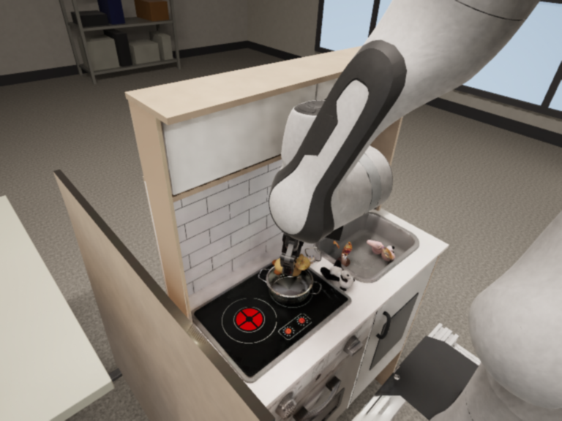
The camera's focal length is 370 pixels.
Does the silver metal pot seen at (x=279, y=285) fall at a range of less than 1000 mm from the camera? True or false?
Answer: true
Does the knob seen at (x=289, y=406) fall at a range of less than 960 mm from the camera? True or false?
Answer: true
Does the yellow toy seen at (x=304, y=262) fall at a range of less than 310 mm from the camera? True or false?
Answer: false
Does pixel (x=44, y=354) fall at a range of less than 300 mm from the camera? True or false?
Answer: false
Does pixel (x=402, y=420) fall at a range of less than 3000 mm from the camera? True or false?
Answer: true
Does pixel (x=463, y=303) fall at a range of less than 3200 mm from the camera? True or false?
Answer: true
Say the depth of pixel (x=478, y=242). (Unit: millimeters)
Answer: 2025 mm
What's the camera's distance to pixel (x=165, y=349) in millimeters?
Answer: 696 mm
